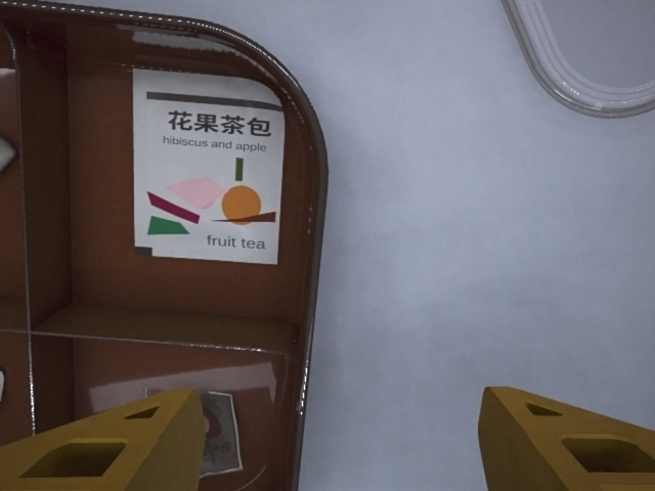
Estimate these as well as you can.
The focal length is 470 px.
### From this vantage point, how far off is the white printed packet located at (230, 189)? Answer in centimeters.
22.2 centimeters

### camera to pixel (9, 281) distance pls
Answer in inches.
9.3 inches

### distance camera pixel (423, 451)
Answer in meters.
0.270 meters

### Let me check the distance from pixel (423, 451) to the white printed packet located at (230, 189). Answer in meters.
0.182 meters

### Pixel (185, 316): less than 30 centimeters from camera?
yes

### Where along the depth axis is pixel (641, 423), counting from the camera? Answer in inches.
10.6 inches

